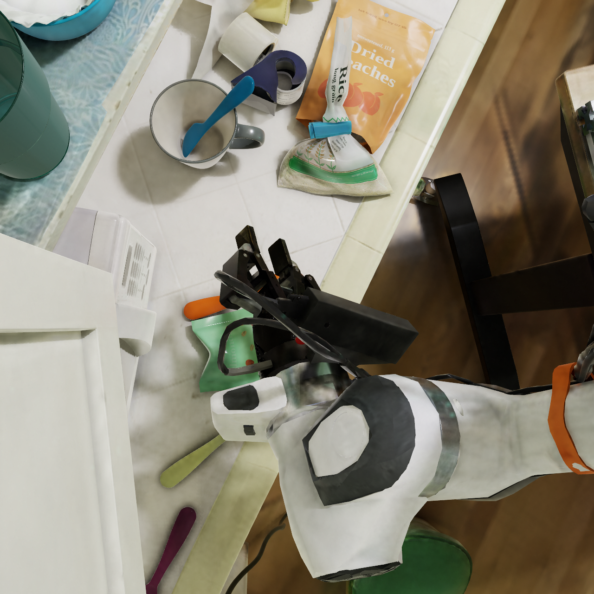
In the comparison between the green spoon at [194, 461] and the spot at [67, 197], the closer to the camera is the spot at [67, 197].
In the comparison between the spot at [142, 468] and the spot at [589, 474], the closer to the camera is the spot at [142, 468].
In the comparison between the blue knife at [230, 103] and the spot at [399, 324], the closer to the camera is the spot at [399, 324].
In the comparison between the spot at [1, 198] and the tape dispenser at [266, 98], the closer to the camera is the spot at [1, 198].
In the comparison between the spot at [409, 29] and the spot at [22, 529], the closer to the camera is the spot at [22, 529].
The distance from the blue knife at [230, 103] to the tape dispenser at [266, 98] is 5.0 inches.
The estimated distance from the spot at [22, 529] to the green spoon at [194, 461] is 21.6 inches.
Going straight from the spot at [142, 468] to the spot at [409, 29] covers 25.6 inches.
